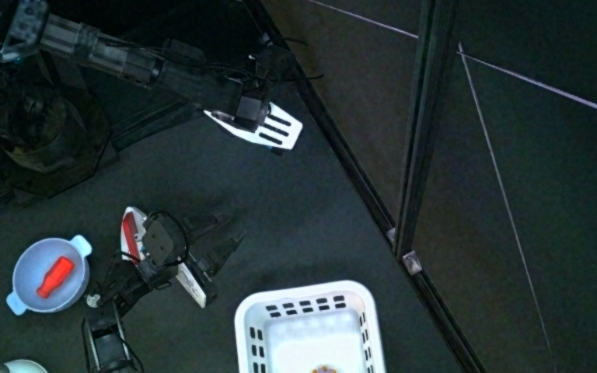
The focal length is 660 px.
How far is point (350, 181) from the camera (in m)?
1.095
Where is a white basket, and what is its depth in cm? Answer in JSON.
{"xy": [285, 342], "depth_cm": 102.2}
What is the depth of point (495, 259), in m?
0.627
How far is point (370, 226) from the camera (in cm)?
107.3
